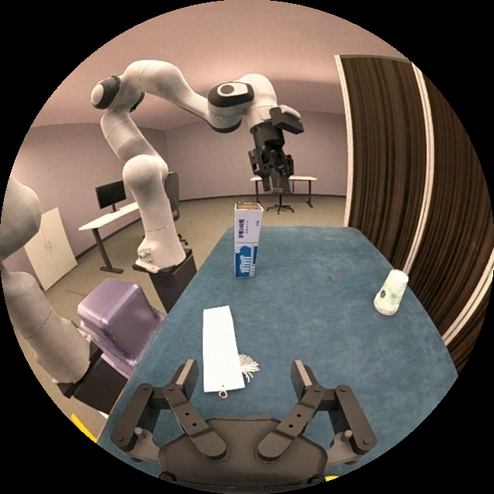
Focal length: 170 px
What's the remaining forward stroke to the pale rectangular tag near (218, 350)? [metres]
0.161
What's the remaining forward stroke to pixel (256, 336)? [metres]
0.189
What's the remaining forward stroke to pixel (312, 267)? [metres]
0.389
What's the remaining forward stroke to pixel (271, 415)? [metres]
0.039
wrist view, fingers at pixel (312, 267), up or down?
up
Relative to the gripper, how far over to the left or right is the pale rectangular tag near (218, 350)? [metres]
left by 0.055
which way to nudge the arm for pixel (312, 267), left or right
right
What's the left-right and up-down distance between where the gripper is pointing and pixel (271, 415)? [metres]
right by 0.040 / down by 0.147
